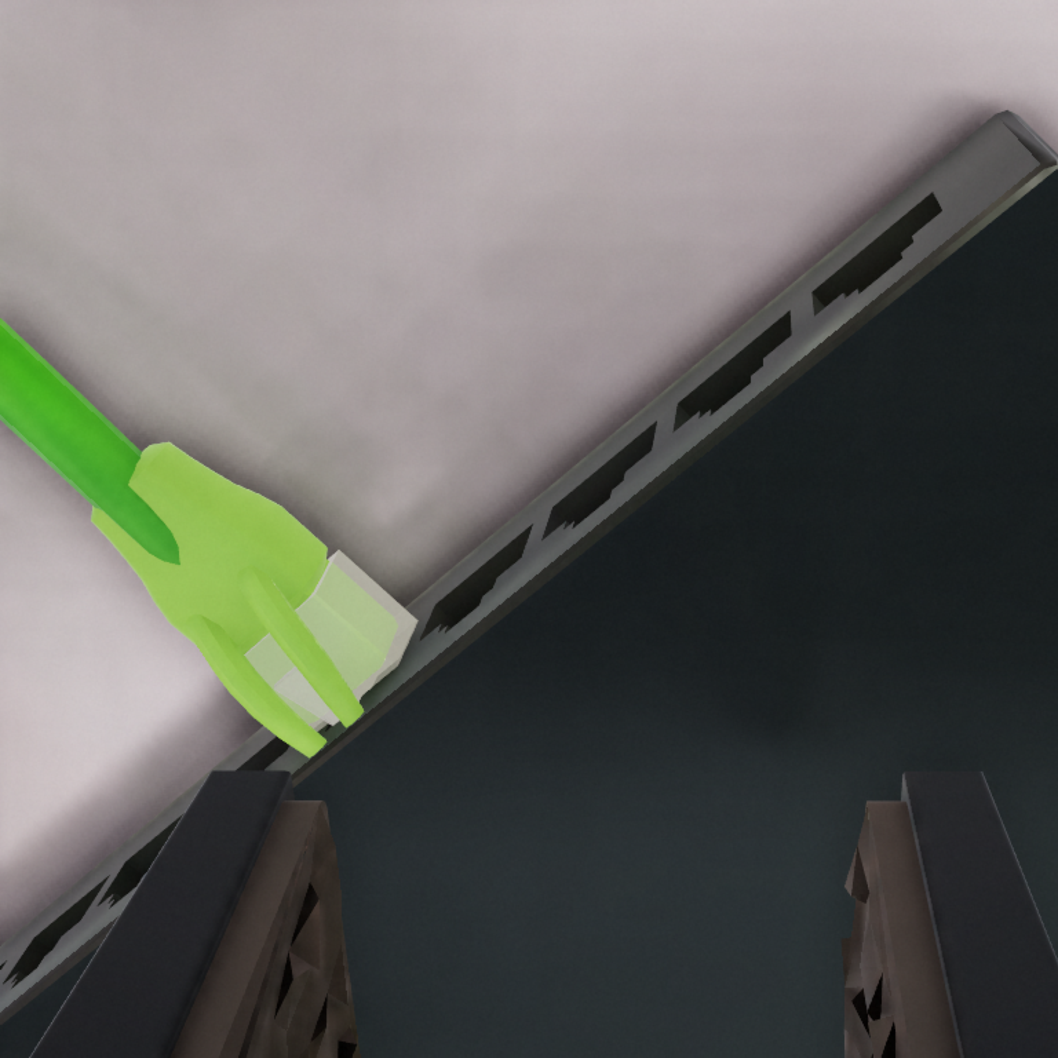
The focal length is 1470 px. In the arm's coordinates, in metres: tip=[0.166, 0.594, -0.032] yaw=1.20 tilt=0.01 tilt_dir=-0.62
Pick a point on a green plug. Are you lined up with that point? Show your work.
Green plug: pixel (346, 630)
Going straight down, the gripper lands at: (633, 646)
Error right in the picture: about -0.023 m
Error up in the picture: about -0.001 m
Picture right, in the arm's axes = (cos(yaw), sin(yaw)) = (cos(1.20), sin(1.20)) = (0.362, 0.932)
Picture up, in the arm's axes = (-sin(yaw), cos(yaw)) = (-0.932, 0.362)
Move = error right * picture right + error up * picture up = -0.023 * (0.362, 0.932) + (-0.001) * (-0.932, 0.362) = (-0.007, -0.022) m
Goal = tip + move = (0.166, 0.594) + (-0.007, -0.022) = (0.159, 0.572) m
Distance to move = sqrt((-0.007)^2 + (-0.022)^2) = 0.023 m
Lined up (within 0.02 m)? 0.023 >= 0.02, so no
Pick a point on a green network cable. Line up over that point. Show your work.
Green network cable: pixel (83, 441)
Going straight down, the gripper lands at: (633, 646)
Error right in the picture: about -0.042 m
Error up in the picture: about 0.015 m
Picture right, in the arm's axes = (cos(yaw), sin(yaw)) = (cos(1.20), sin(1.20)) = (0.362, 0.932)
Picture up, in the arm's axes = (-sin(yaw), cos(yaw)) = (-0.932, 0.362)
Move = error right * picture right + error up * picture up = -0.042 * (0.362, 0.932) + 0.015 * (-0.932, 0.362) = (-0.029, -0.034) m
Goal = tip + move = (0.166, 0.594) + (-0.029, -0.034) = (0.137, 0.560) m
Distance to move = sqrt((-0.029)^2 + (-0.034)^2) = 0.045 m
Already lined up (within 0.02 m)? 0.045 >= 0.02, so no
